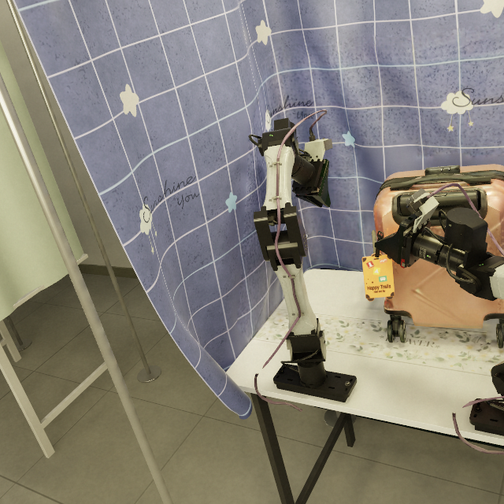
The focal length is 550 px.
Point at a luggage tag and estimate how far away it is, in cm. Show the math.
Pixel: (376, 285)
Opposite edges: (374, 230), (380, 297)
Apparent size = √((380 - 374)² + (297 - 230)²) = 67 px
Actual size ≈ 15.9 cm
Distance from the camera = focal length × actual size / apparent size = 550 × 15.9 / 67 = 130.5 cm
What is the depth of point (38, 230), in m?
2.28
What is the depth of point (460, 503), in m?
1.80
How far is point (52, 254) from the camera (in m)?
2.34
